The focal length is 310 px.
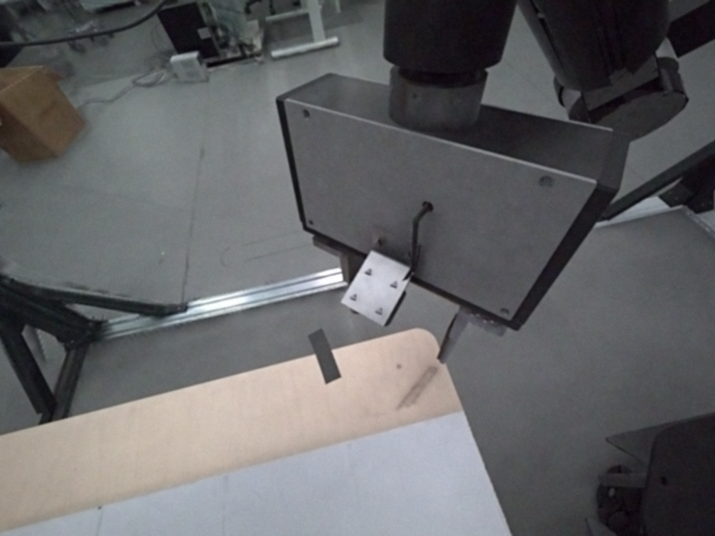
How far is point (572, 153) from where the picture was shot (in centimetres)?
10.6

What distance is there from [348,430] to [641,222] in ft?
4.53

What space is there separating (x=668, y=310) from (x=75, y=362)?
1960 millimetres

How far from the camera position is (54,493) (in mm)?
336

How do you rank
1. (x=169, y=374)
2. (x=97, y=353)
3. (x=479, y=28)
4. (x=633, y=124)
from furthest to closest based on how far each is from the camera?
(x=97, y=353) → (x=169, y=374) → (x=633, y=124) → (x=479, y=28)

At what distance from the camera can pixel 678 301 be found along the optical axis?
0.97 metres

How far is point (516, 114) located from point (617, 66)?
13.3 centimetres

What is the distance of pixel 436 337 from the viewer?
999 mm

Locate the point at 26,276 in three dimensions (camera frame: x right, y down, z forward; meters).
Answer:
(-1.457, 0.040, 1.368)

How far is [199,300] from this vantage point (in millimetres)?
1189

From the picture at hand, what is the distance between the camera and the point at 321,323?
1074mm

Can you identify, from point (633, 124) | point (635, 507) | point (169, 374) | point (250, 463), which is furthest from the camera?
point (169, 374)

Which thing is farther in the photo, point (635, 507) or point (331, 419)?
point (635, 507)

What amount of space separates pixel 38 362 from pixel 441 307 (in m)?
1.45

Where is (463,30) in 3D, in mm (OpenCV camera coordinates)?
(32, -71, 93)

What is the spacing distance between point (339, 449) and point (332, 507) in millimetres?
47

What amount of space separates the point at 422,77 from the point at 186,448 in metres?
0.42

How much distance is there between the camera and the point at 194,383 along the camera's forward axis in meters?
1.01

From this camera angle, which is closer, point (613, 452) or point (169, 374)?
point (613, 452)

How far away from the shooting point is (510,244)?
124mm

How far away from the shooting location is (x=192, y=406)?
370 mm

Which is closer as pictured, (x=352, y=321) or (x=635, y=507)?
(x=635, y=507)

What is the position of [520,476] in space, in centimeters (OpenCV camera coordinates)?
(41.1, 52.6, 77.6)
